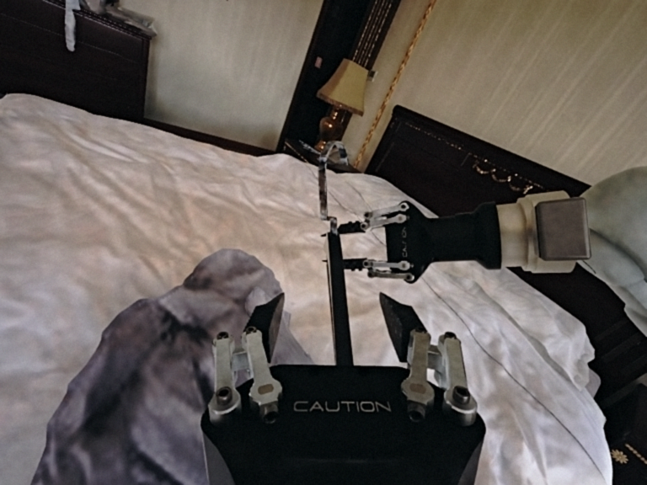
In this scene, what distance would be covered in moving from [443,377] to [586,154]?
1.803 m

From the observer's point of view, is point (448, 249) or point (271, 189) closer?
point (448, 249)

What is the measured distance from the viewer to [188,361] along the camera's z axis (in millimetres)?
413

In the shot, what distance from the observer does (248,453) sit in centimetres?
7.9

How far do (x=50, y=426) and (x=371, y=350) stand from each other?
57.1 cm

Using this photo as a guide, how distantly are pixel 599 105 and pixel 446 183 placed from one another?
769 millimetres

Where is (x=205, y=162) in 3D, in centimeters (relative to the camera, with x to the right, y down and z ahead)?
(-55.3, -37.9, 129.5)

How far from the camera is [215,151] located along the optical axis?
1.428m

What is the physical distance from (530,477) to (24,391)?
891 mm

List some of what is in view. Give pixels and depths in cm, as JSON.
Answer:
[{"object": "black clothes hanger", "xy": [337, 310], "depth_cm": 24.3}]

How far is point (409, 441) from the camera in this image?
0.083m

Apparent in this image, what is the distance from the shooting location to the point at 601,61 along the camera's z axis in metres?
1.317

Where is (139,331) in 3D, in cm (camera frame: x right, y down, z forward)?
(-29.4, 14.2, 43.9)

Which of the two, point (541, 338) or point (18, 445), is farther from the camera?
point (541, 338)

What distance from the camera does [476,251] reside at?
26.6cm

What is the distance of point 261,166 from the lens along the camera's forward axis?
1.602 m

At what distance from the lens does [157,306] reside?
48.3cm

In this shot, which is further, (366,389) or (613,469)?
(613,469)
